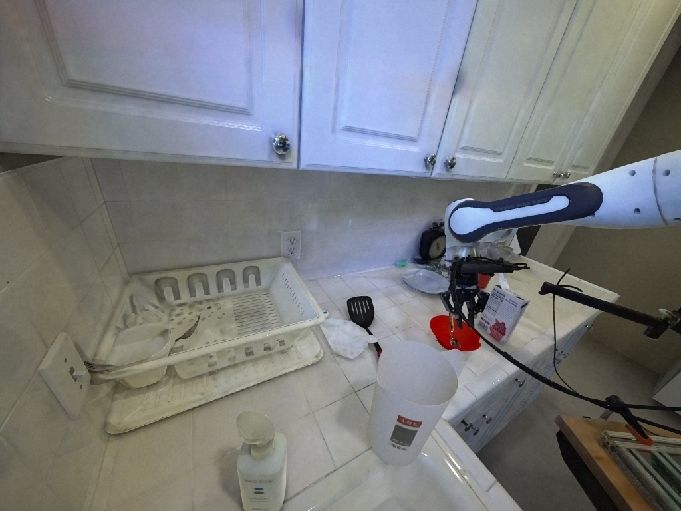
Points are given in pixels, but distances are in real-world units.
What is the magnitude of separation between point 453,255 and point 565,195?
27.9 cm

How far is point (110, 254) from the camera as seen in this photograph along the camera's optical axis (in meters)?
0.557

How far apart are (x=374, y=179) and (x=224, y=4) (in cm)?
66.9

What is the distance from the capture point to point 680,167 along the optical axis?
0.321 metres

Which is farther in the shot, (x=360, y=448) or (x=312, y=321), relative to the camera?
(x=312, y=321)

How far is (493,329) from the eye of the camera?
79.0cm

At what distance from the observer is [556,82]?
72.9 cm

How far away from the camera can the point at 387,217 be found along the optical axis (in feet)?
3.402

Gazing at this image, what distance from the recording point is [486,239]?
547 mm

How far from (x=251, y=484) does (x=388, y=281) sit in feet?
2.720

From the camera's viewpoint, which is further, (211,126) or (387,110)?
(387,110)

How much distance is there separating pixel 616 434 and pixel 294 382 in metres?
0.796

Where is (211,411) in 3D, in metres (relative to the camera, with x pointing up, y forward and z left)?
(-0.327, 0.490, 0.270)

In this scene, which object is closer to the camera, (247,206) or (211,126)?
(211,126)

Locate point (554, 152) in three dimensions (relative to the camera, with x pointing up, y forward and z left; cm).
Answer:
(39.8, 90.7, -83.1)

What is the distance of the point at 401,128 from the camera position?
1.743ft

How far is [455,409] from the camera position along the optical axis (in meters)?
0.552
